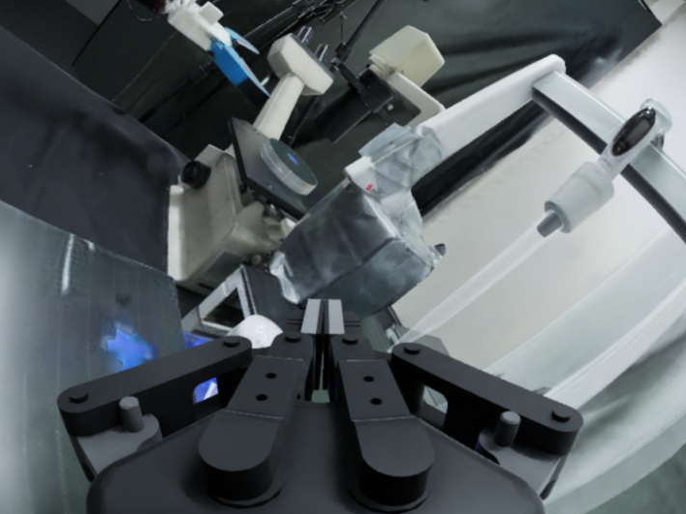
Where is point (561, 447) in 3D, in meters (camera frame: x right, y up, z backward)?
(0.049, -0.043, -0.065)

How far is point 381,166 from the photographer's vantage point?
0.34 metres

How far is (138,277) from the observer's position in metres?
0.20

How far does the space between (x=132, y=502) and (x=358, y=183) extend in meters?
0.33

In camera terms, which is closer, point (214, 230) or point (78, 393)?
point (78, 393)

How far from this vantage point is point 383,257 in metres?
0.33

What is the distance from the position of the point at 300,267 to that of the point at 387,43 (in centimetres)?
32.6

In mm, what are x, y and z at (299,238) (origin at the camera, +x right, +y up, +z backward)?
(-44, 19, -373)

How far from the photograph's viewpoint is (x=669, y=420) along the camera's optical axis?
0.16 metres

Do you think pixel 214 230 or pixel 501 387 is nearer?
pixel 501 387

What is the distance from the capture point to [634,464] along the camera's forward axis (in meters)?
0.17

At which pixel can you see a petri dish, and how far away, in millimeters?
(265,156), 454 millimeters

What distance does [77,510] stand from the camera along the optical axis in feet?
0.29

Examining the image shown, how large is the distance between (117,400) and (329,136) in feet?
1.45

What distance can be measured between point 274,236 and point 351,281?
135 mm

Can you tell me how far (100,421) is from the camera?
0.212 ft

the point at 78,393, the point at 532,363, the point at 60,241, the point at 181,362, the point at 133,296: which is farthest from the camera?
the point at 532,363

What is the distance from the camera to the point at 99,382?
0.07 metres
